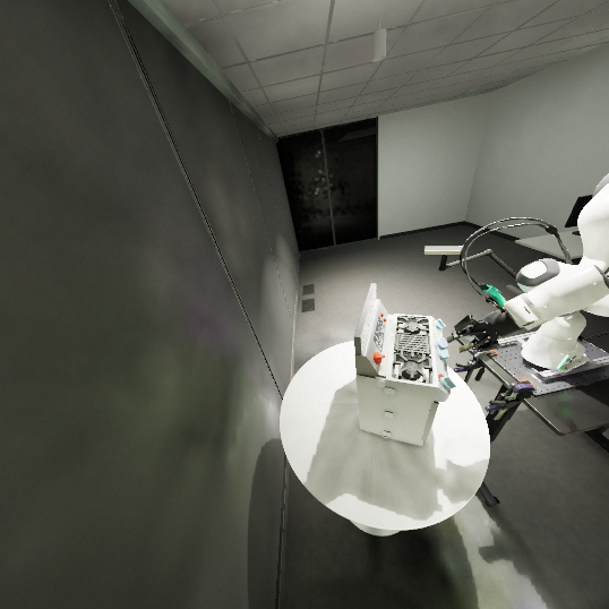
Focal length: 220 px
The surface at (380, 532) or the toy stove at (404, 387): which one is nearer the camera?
Looks like the toy stove at (404, 387).
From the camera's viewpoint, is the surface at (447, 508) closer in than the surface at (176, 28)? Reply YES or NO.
YES
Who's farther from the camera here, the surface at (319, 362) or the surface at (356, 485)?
The surface at (319, 362), it's more distant.
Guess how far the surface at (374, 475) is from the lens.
The surface at (374, 475) sits about 720 mm away.
